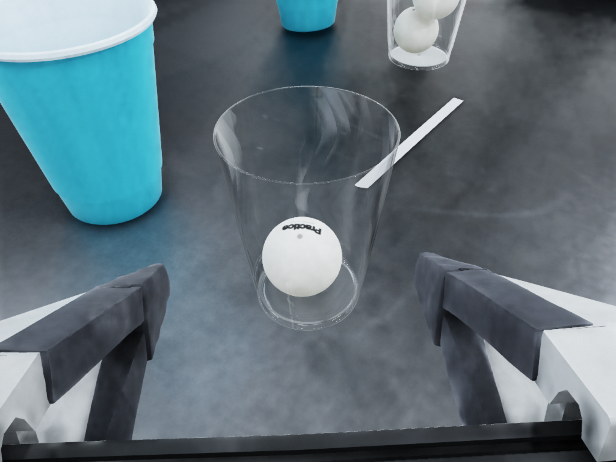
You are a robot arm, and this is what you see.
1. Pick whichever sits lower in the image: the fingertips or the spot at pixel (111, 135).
The fingertips
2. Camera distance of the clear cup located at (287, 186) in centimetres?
18.8
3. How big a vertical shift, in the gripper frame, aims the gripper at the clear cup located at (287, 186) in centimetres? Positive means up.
+1.4
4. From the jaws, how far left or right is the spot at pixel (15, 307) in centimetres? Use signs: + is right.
-14.2
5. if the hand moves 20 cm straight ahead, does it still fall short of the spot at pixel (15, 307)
Nope
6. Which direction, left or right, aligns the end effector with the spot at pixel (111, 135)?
left
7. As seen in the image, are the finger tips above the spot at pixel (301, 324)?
Yep
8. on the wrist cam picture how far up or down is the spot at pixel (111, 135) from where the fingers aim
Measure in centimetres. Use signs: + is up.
+0.4
